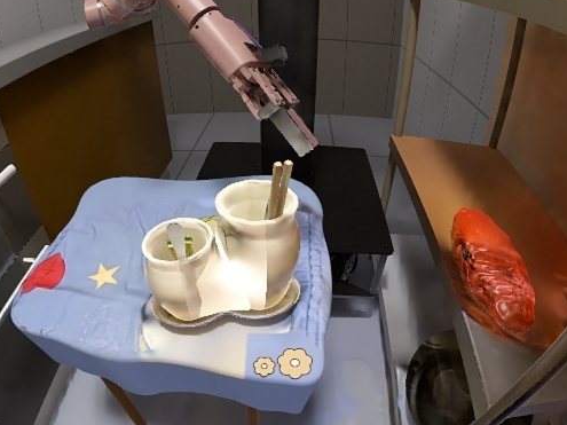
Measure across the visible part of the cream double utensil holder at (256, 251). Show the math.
True size ≈ 16.6 cm
Opposite edges: (145, 261), (299, 237)
Apparent size = √((299 - 145)² + (261 - 237)²) = 156 px
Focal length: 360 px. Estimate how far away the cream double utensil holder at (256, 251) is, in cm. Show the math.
Depth = focal length × true size / apparent size = 360 × 16.6 / 156 = 38.3 cm
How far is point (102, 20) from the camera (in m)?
0.59
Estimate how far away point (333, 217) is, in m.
0.96
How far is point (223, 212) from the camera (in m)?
0.36
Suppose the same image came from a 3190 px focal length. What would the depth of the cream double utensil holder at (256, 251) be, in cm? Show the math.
Depth = focal length × true size / apparent size = 3190 × 16.6 / 156 = 339.4 cm
